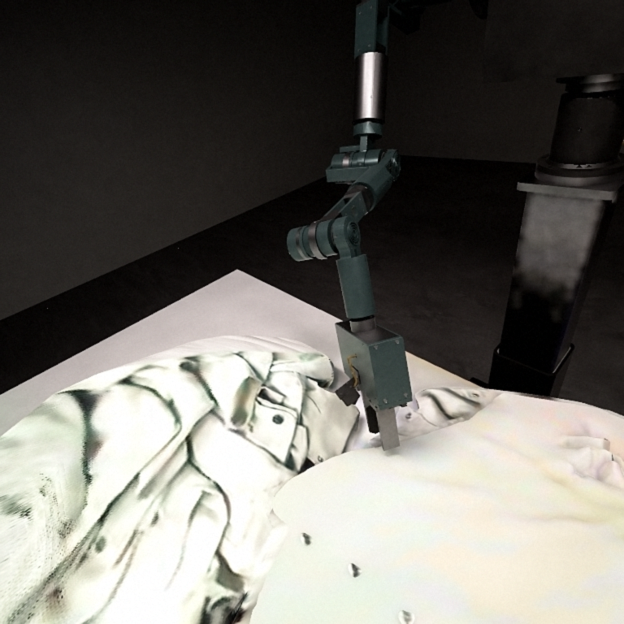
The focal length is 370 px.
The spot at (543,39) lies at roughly 54 cm from the camera.
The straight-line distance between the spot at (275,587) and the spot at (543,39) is 81 cm.
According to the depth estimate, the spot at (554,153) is 63 cm from the camera.
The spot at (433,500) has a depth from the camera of 44 cm.
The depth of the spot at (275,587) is 40 cm.
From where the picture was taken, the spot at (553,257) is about 70 cm away.
